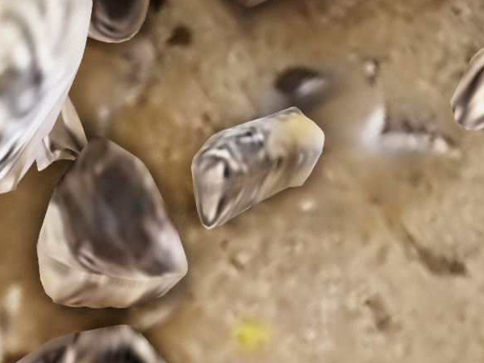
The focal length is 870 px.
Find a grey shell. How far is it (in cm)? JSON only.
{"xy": [294, 148], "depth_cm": 23.6}
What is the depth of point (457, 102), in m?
0.215
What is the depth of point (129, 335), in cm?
22.1
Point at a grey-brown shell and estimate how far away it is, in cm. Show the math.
Location: (103, 213)
Opposite edges: (74, 159), (127, 307)
Size in the image = sqrt((127 - 74)^2 + (307 - 159)^2) = 157 px
Real size: about 4.4 cm
Distance from the camera = focal length * real size / size in the image = 870 * 4.4 / 157 = 24.4 cm
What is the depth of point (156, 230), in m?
0.234
